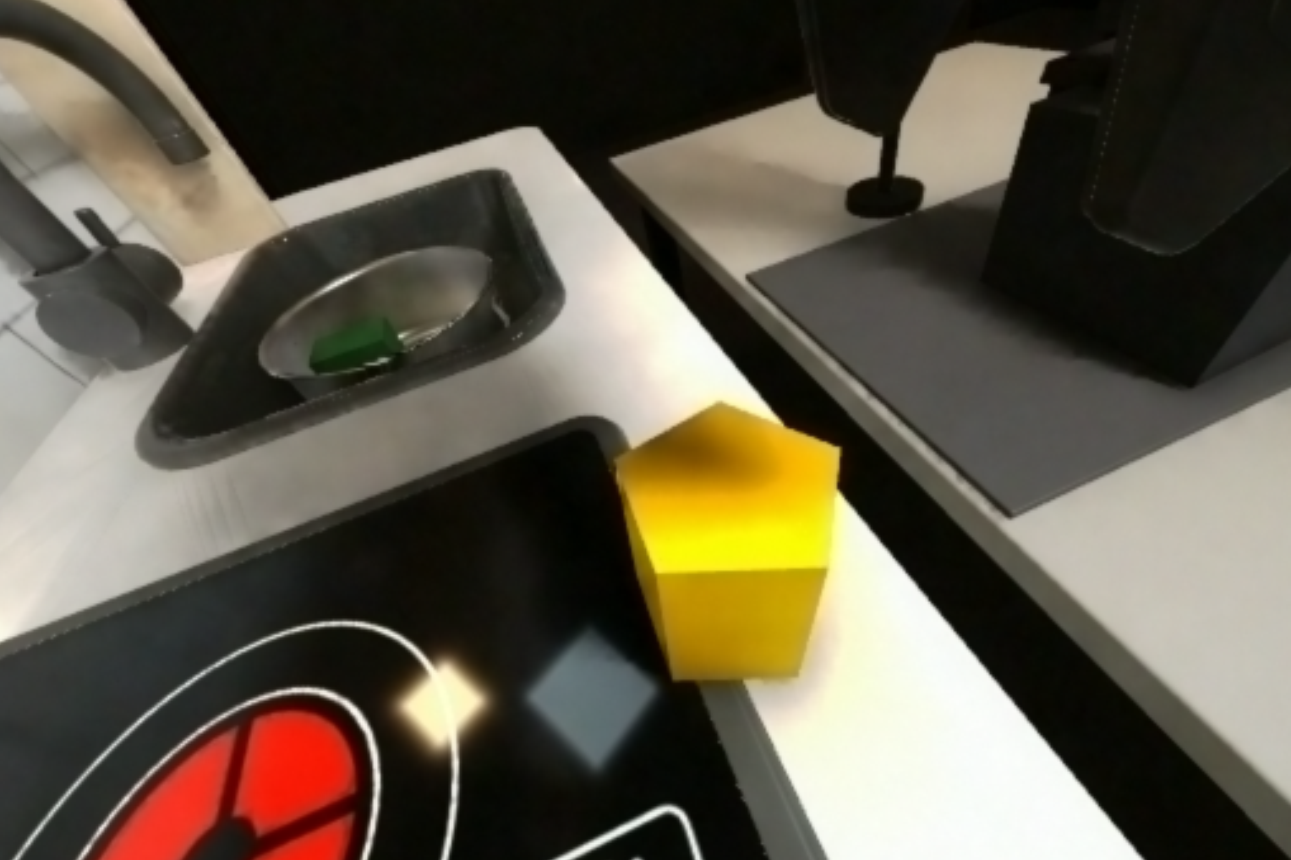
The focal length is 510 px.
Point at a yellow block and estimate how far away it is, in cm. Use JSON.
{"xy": [713, 587], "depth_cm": 7.5}
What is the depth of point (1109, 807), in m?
0.485
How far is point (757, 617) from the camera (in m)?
0.082
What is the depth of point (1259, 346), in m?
0.269
